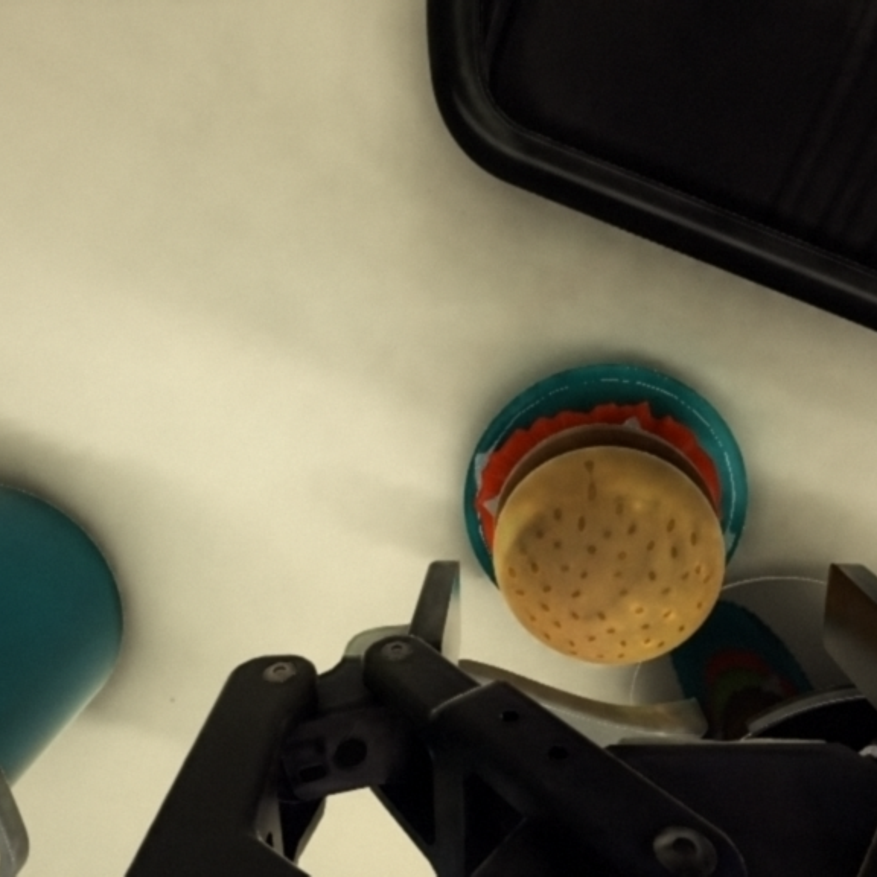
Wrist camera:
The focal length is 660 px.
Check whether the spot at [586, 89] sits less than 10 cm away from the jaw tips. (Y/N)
N
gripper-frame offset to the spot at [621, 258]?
right: 0.7 cm, then up: 8.0 cm, then forward: 7.7 cm
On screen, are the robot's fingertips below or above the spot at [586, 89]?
below
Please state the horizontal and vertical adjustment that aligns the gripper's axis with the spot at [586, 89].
left: 0.7 cm, then up: 13.2 cm
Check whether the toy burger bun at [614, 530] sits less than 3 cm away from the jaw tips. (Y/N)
Y
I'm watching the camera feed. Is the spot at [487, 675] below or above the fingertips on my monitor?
below
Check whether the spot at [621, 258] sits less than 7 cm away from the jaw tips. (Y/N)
N
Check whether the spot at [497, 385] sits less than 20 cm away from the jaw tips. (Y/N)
Y
